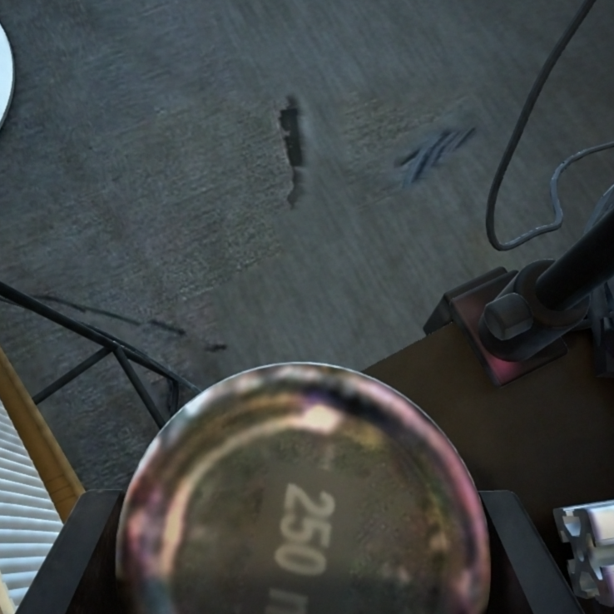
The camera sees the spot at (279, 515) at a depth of 0.092 m.
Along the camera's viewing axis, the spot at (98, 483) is 1.031 m out.
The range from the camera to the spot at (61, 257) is 1.158 m.
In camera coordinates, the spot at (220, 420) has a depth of 0.096 m.
